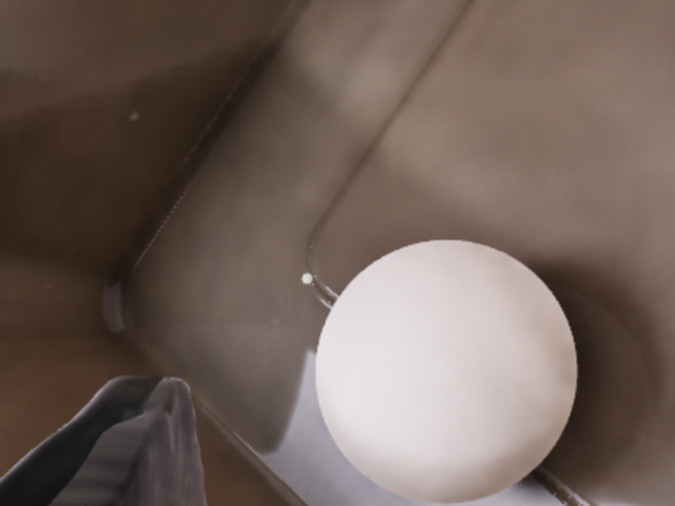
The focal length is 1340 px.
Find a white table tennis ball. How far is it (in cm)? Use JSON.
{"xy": [395, 356], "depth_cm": 18.8}
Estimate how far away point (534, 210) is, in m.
0.23
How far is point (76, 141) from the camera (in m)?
0.24
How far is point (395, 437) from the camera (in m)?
0.19
